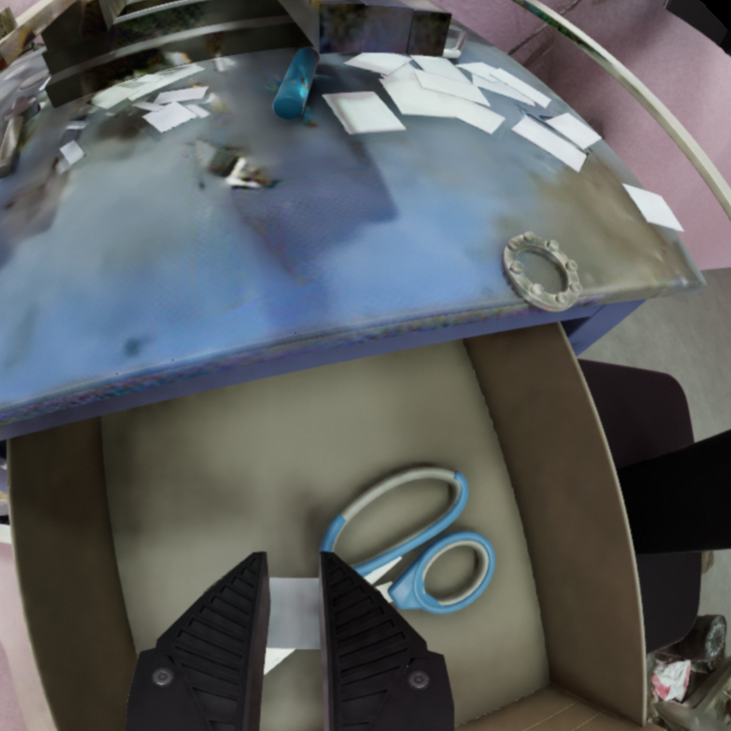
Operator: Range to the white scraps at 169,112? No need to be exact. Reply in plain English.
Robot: The depth is 10 cm.
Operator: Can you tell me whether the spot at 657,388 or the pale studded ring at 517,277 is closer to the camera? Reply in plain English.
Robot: The pale studded ring at 517,277 is the nearer one.
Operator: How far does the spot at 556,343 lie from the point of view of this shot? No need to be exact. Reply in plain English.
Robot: Roughly 15 cm from the viewpoint.
